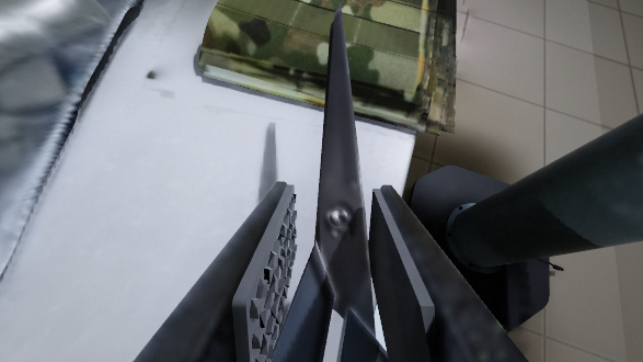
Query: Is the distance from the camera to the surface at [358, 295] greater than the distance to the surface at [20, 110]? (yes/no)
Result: No
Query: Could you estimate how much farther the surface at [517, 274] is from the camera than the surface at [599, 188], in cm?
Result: 38.7 cm
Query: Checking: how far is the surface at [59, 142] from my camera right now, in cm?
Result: 13.4 cm
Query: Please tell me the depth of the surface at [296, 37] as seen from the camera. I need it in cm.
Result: 15.7 cm
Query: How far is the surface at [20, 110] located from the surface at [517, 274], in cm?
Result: 101.8 cm
